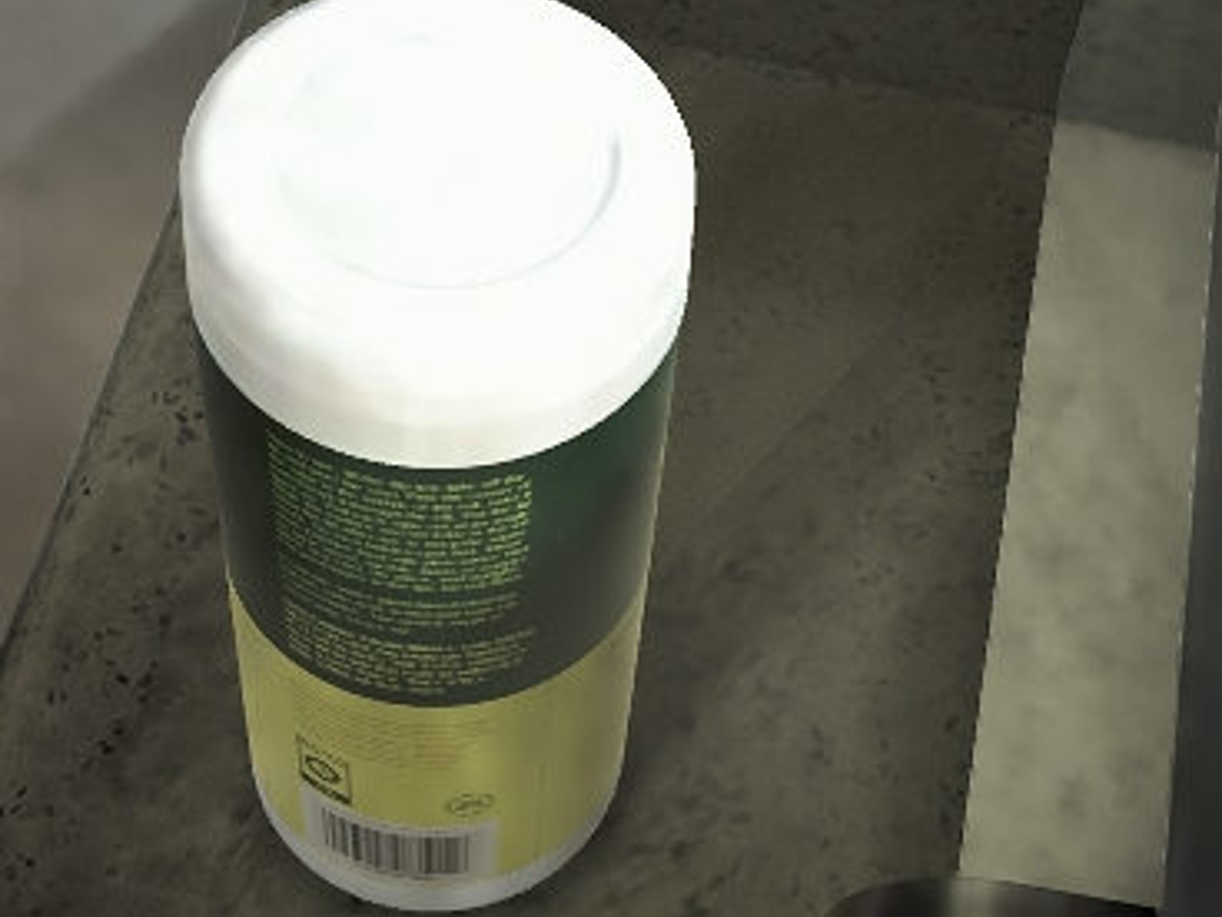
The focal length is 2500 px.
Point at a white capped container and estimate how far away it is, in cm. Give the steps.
Pixel: (506, 586)
Endpoints: (233, 611), (640, 620)
Apparent size = sqrt((640 - 233)^2 + (620 - 611)^2) = 407 px
Physical size: about 7.9 cm
Depth = focal length * physical size / apparent size = 2500 * 7.9 / 407 = 48.5 cm
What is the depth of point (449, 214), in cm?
40.0
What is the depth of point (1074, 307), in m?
0.519
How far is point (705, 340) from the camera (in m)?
0.659
